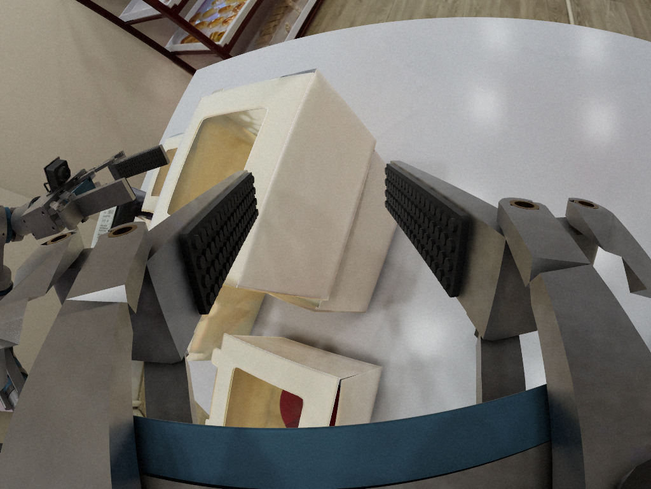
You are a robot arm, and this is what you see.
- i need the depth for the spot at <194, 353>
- 12.1 inches
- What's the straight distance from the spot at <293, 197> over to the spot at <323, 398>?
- 5.6 inches
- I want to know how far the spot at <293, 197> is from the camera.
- 6.9 inches
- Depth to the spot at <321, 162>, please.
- 7.4 inches
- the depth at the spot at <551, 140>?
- 9.3 inches
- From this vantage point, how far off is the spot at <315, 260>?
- 8.0 inches
